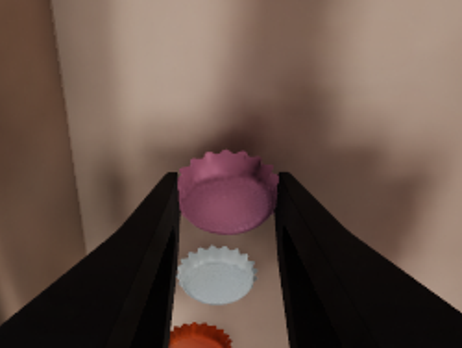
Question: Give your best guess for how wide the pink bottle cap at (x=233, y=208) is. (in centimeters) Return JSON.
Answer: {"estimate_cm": 2.6}

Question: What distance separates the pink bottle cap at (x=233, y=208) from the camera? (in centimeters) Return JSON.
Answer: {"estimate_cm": 10.1}

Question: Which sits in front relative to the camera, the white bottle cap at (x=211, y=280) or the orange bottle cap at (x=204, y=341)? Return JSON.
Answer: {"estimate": "white bottle cap"}

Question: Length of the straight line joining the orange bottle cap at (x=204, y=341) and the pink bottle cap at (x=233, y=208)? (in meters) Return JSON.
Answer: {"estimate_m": 0.086}

